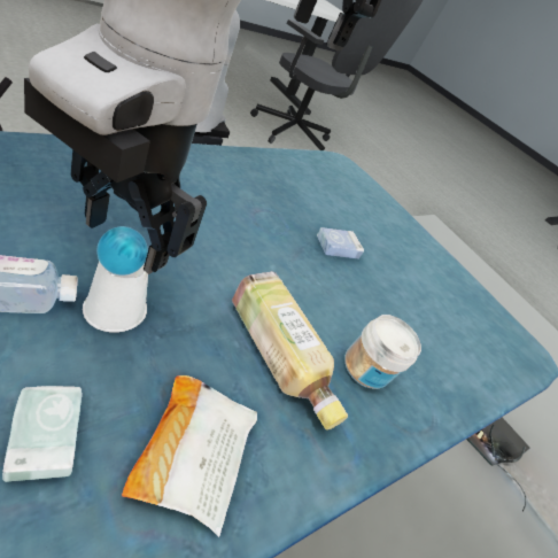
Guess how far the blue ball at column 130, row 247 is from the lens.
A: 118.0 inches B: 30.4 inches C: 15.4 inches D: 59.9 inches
C: 15.4 inches
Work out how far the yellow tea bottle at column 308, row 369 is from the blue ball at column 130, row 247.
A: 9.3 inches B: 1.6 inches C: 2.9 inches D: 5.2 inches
A: 9.3 inches
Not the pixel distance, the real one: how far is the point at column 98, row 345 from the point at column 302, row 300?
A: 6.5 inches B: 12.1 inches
B: 12.1 inches
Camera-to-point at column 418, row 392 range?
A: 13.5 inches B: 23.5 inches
B: 23.5 inches
